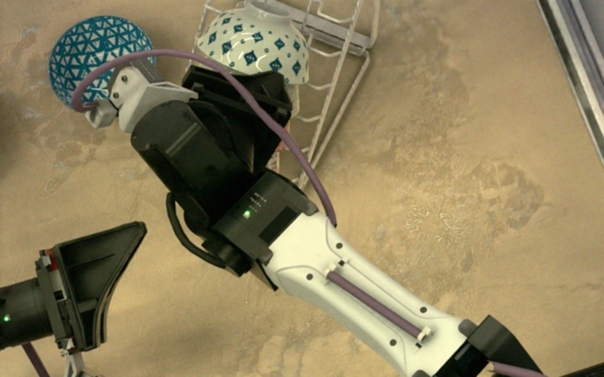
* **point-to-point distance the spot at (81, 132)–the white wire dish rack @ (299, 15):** 0.3 m
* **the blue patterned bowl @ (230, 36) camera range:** 1.5 m
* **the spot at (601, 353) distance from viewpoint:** 1.6 m
